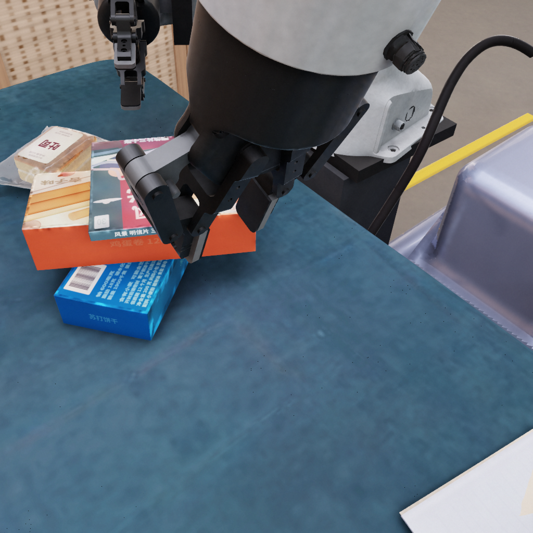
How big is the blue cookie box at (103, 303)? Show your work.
True span ≈ 11.4 cm
Endpoints: (58, 307), (171, 298)
Apparent span = √((171 - 58)² + (307 - 298)²) = 113 px
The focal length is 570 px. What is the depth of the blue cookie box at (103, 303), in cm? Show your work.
Distance = focal length × true span / apparent span = 570 × 11.4 / 113 = 57.5 cm
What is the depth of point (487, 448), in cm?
50.6
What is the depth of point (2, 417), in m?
0.514
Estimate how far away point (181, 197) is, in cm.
29.6
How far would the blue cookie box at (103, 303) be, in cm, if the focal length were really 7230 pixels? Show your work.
Distance = focal length × true span / apparent span = 7230 × 11.4 / 113 = 729.4 cm
